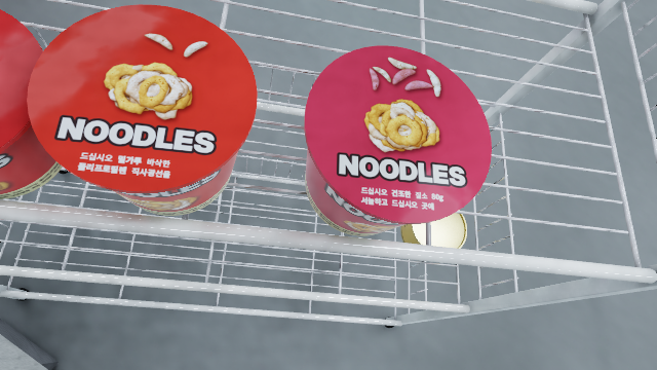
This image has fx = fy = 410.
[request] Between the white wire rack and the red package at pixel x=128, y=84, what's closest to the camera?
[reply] The red package.
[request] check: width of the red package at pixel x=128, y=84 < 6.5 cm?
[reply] No.
